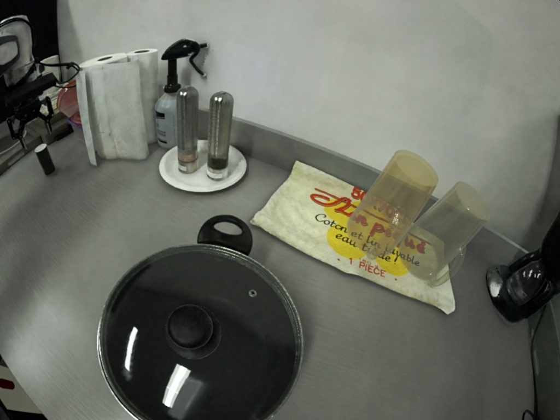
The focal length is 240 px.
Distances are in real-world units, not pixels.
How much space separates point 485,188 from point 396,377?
50.4 cm

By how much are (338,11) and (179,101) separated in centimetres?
37.8

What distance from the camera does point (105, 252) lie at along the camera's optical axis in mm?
376

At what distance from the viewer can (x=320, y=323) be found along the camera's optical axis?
0.377 m

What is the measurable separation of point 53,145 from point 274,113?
2.532ft

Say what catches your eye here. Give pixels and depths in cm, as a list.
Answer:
- black spice jar (45, 161): 42.6 cm
- tall cylindrical container (189, 151): 52.2 cm
- lid (184, 304): 23.2 cm
- white paper towel roll (135, 106): 46.5 cm

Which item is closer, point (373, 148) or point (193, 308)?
point (193, 308)

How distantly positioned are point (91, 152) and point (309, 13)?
0.631m

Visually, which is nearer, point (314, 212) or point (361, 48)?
point (361, 48)

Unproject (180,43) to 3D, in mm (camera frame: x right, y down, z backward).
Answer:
(-241, -401, -449)

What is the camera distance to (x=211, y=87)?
1.903 feet

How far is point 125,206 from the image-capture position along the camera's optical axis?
0.460m

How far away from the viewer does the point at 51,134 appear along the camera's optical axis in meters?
0.542

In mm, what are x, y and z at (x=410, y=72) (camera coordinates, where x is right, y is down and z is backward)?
(272, -286, -392)

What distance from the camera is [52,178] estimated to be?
0.461 m

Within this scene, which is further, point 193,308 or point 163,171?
point 163,171

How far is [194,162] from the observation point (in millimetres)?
554

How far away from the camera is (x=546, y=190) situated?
367mm
